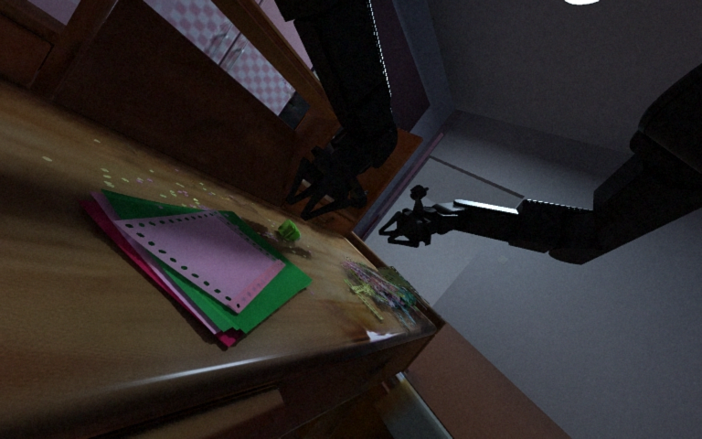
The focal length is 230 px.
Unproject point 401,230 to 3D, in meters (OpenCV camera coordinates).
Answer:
(0.119, 0.025, 0.540)

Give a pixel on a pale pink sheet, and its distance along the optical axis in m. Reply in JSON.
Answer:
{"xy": [144, 255], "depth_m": 0.164}

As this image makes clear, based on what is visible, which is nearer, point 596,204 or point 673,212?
point 673,212

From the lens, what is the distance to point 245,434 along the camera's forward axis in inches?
5.39

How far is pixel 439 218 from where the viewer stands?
0.576 metres

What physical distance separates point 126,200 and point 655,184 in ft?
1.954

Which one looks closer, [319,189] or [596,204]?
[319,189]

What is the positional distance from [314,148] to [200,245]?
242 mm

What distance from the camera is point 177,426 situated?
0.117m

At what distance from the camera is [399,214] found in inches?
23.12

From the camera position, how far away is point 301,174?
14.81 inches

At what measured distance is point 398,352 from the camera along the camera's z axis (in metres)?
0.416

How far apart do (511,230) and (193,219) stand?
2.128ft

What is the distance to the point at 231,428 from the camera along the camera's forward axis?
0.132m

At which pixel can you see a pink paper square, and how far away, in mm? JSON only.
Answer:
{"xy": [203, 247], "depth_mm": 208}

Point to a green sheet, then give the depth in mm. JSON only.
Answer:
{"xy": [277, 297], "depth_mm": 218}

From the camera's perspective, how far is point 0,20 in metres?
0.231

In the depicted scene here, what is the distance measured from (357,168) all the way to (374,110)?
88 millimetres

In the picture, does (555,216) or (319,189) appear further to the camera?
(555,216)

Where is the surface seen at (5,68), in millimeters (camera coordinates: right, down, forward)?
(-370, -162, 247)
